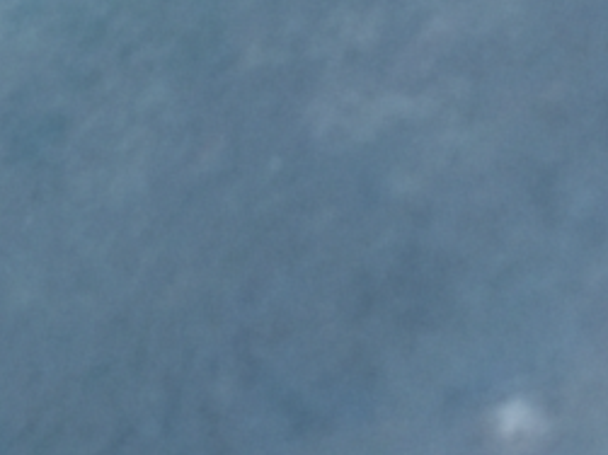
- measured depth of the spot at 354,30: 462 mm
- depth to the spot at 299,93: 456 mm
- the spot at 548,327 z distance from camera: 343 mm
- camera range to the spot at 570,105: 389 mm
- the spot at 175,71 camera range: 501 mm
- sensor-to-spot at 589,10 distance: 410 mm
